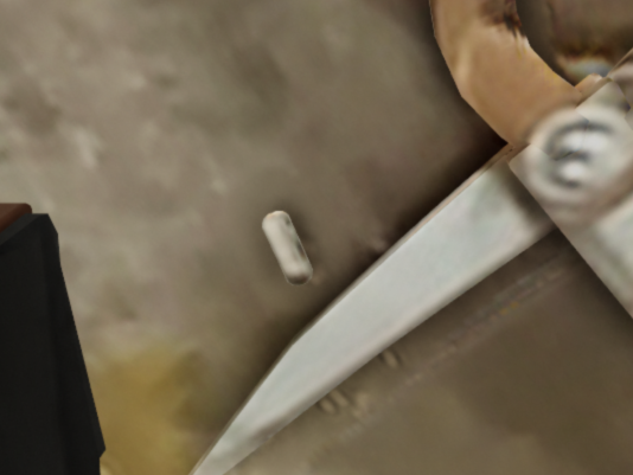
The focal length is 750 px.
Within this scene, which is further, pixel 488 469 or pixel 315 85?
pixel 488 469

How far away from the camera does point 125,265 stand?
140 mm

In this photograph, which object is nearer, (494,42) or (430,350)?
(494,42)

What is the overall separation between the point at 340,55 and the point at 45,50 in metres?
0.05

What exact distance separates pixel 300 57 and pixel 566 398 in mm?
83

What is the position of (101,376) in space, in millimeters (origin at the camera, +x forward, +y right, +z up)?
(150, -43, -28)

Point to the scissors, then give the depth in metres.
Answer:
(587, 188), 0.119 metres

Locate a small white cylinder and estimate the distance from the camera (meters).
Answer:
[289, 246], 0.132 meters

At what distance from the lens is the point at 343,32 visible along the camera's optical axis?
0.12 metres

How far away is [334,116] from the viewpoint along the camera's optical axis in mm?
128

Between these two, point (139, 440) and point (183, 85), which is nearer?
point (183, 85)

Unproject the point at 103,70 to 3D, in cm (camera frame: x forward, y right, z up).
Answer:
(12.7, -3.6, 2.8)

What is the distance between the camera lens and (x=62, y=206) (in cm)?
13.6

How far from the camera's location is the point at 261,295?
0.14 metres

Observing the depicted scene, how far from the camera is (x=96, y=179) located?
13.4cm

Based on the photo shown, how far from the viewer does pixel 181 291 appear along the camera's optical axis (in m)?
0.14

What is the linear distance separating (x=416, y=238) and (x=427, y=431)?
46 mm

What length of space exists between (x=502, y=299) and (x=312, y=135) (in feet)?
0.15

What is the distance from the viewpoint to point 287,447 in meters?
0.15
